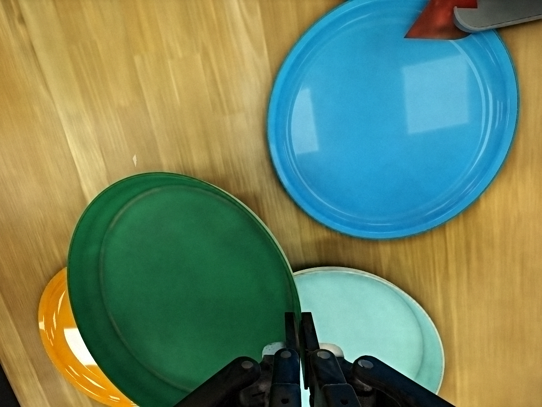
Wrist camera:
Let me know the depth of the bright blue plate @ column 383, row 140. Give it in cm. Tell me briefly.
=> It's roughly 22.8 cm from the lens.
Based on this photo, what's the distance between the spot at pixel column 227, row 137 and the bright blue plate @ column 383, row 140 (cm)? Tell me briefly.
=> 12.4 cm
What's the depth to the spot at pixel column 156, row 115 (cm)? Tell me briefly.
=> Around 24.6 cm.
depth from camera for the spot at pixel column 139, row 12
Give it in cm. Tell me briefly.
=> It's 22.7 cm away.
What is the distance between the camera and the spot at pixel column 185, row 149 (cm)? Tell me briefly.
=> Close to 25.0 cm.
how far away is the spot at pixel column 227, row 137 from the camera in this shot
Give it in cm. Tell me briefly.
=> Looks like 24.4 cm.
